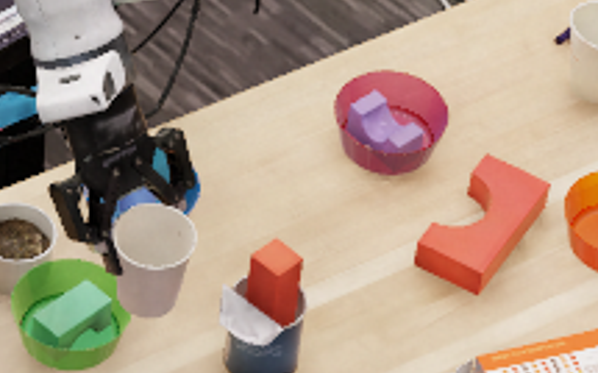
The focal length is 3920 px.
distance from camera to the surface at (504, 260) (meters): 3.98
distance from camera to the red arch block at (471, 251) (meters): 3.94
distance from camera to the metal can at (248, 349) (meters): 3.80
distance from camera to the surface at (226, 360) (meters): 3.85
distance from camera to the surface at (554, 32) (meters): 4.22
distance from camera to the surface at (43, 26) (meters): 3.55
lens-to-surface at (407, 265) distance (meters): 3.97
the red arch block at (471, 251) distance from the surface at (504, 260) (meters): 0.06
